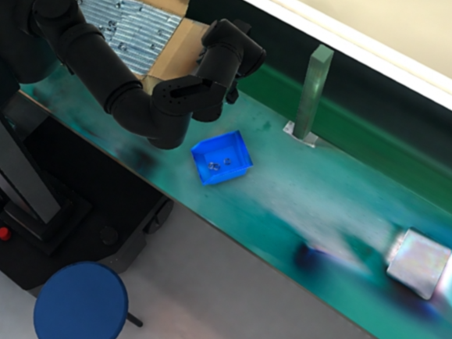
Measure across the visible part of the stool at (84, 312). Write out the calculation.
Physical size ~ 27.6 cm
Opposite edges: (45, 284), (117, 336)
Size in pixels = sqrt((117 - 45)**2 + (336 - 284)**2) = 89 px
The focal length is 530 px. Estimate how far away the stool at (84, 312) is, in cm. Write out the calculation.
Distance from the camera = focal length * physical size / size in pixels = 530 * 27.6 / 89 = 164.4 cm
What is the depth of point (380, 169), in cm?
152.1
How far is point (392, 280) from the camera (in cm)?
134.1
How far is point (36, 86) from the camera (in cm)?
162.2
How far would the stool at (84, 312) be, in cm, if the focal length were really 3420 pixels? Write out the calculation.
Distance from the camera = focal length * physical size / size in pixels = 3420 * 27.6 / 89 = 1060.6 cm
